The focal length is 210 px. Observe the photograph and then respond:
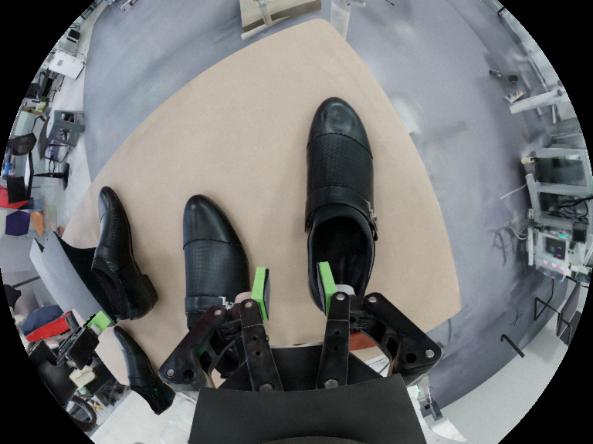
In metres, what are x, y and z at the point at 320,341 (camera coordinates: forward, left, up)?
(0.310, -0.040, -0.203)

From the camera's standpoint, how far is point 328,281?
132 mm

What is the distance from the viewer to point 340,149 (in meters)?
0.22

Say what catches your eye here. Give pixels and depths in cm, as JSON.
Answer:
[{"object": "black shoe", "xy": [154, 388], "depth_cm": 32.2}]

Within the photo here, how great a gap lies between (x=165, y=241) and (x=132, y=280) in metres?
0.10

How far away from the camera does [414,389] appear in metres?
0.35

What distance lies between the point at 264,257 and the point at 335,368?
9.37 inches

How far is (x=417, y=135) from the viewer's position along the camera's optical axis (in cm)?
104.8

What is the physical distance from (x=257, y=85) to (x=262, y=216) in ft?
0.67

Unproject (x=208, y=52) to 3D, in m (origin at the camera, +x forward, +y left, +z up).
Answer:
(1.080, 0.665, 1.280)

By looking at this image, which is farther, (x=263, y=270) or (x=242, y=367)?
(x=263, y=270)

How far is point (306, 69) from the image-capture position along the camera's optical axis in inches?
10.02

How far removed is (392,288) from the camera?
0.940 feet

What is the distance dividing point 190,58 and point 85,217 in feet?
4.89

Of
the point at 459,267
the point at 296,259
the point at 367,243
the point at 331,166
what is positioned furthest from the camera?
the point at 459,267

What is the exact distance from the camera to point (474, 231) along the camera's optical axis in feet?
3.55

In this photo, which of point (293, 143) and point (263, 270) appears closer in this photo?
point (263, 270)

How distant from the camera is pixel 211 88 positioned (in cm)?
27.0
